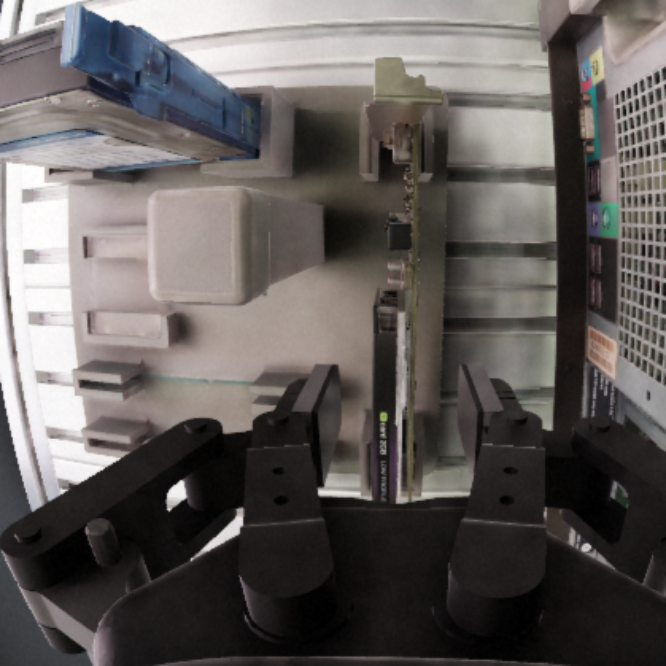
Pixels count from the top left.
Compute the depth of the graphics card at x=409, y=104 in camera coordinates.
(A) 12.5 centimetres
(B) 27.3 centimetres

A

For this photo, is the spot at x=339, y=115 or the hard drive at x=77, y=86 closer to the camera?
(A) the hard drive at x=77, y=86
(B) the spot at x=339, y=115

A

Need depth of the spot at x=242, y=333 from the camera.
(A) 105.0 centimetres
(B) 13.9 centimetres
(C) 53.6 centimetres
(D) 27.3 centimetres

D

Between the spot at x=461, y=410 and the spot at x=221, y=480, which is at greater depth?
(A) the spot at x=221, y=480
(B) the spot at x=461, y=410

B

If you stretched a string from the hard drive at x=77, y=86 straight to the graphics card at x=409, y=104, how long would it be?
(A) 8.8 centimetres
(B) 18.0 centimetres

A

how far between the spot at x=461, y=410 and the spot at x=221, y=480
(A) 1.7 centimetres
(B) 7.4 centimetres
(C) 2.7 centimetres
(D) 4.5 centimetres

B

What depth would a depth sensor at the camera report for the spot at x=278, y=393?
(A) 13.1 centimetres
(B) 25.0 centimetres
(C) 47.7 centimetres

B

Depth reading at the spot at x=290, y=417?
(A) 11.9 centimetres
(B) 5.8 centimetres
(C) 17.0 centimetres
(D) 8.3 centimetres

A

